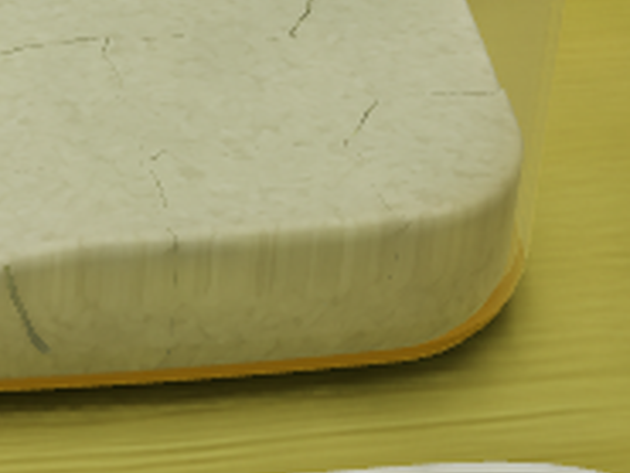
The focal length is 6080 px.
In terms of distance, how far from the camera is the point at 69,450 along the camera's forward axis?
117.6 centimetres

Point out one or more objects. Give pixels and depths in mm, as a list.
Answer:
- clear container (202,131): 1141 mm

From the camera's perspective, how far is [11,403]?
1.186 meters

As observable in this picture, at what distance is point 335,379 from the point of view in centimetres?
119.9

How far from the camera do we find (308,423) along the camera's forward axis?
1.188 meters

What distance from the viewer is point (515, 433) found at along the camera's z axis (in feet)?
3.903
